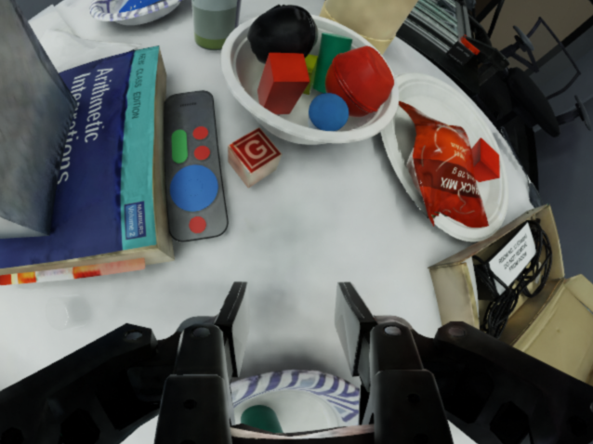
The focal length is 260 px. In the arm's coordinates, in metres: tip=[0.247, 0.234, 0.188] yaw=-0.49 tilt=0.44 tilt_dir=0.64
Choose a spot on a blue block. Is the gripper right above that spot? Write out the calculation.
Blue block: pixel (332, 110)
Going straight down, the gripper lands at: (266, 292)
Gap right in the picture: about 0.038 m
Gap up in the picture: about 0.128 m
Picture right, in the arm's axes = (cos(yaw), sin(yaw)) = (cos(-0.49), sin(-0.49)) = (0.882, -0.471)
Picture up, in the arm's axes = (-sin(yaw), cos(yaw)) = (0.471, 0.882)
Move = gap right * picture right + gap up * picture up = 0.038 * (0.882, -0.471) + 0.128 * (0.471, 0.882) = (0.094, 0.095) m
Target = tip + move = (0.247, 0.234) + (0.094, 0.095) = (0.341, 0.329) m
Distance to move = sqrt(0.094^2 + 0.095^2) = 0.134 m
Lined up (within 0.02 m)? 0.134 >= 0.02, so no
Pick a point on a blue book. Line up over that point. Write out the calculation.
Blue book: pixel (115, 142)
Going straight down, the gripper lands at: (266, 292)
Gap right in the picture: about -0.118 m
Gap up in the picture: about 0.100 m
Picture right, in the arm's axes = (cos(yaw), sin(yaw)) = (cos(-0.49), sin(-0.49)) = (0.882, -0.471)
Picture up, in the arm's axes = (-sin(yaw), cos(yaw)) = (0.471, 0.882)
Move = gap right * picture right + gap up * picture up = -0.118 * (0.882, -0.471) + 0.100 * (0.471, 0.882) = (-0.057, 0.144) m
Target = tip + move = (0.247, 0.234) + (-0.057, 0.144) = (0.190, 0.378) m
Distance to move = sqrt((-0.057)^2 + 0.144^2) = 0.155 m
Lined up before the move (within 0.02 m)? 0.155 >= 0.02, so no
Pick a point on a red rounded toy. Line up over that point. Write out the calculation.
Red rounded toy: pixel (345, 74)
Going straight down, the gripper lands at: (266, 292)
Gap right in the picture: about 0.049 m
Gap up in the picture: about 0.162 m
Picture right, in the arm's axes = (cos(yaw), sin(yaw)) = (cos(-0.49), sin(-0.49)) = (0.882, -0.471)
Picture up, in the arm's axes = (-sin(yaw), cos(yaw)) = (0.471, 0.882)
Move = gap right * picture right + gap up * picture up = 0.049 * (0.882, -0.471) + 0.162 * (0.471, 0.882) = (0.120, 0.120) m
Target = tip + move = (0.247, 0.234) + (0.120, 0.120) = (0.367, 0.354) m
Distance to move = sqrt(0.120^2 + 0.120^2) = 0.170 m
Lined up before the move (within 0.02 m)? 0.170 >= 0.02, so no
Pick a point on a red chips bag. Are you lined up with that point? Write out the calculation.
Red chips bag: pixel (450, 163)
Going straight down, the gripper lands at: (266, 292)
Gap right in the picture: about 0.161 m
Gap up in the picture: about 0.108 m
Picture right, in the arm's axes = (cos(yaw), sin(yaw)) = (cos(-0.49), sin(-0.49)) = (0.882, -0.471)
Picture up, in the arm's axes = (-sin(yaw), cos(yaw)) = (0.471, 0.882)
Move = gap right * picture right + gap up * picture up = 0.161 * (0.882, -0.471) + 0.108 * (0.471, 0.882) = (0.193, 0.019) m
Target = tip + move = (0.247, 0.234) + (0.193, 0.019) = (0.440, 0.253) m
Distance to move = sqrt(0.193^2 + 0.019^2) = 0.194 m
Lined up (within 0.02 m)? 0.194 >= 0.02, so no
